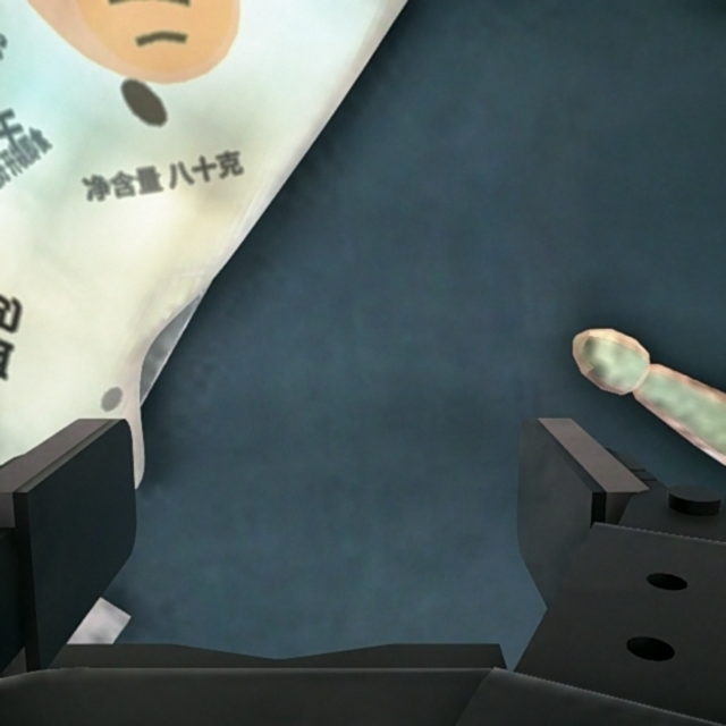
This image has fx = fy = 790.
The drumstick at (601, 354) appears at a camera distance of 18 cm.
Measured from the camera, the point at (503, 477) is 20 cm away.
Checking the point at (387, 635) against the point at (272, 144), the one with less depth is the point at (272, 144).
The vector from the drumstick at (601, 354) to the point at (68, 273) has a length of 12 cm.
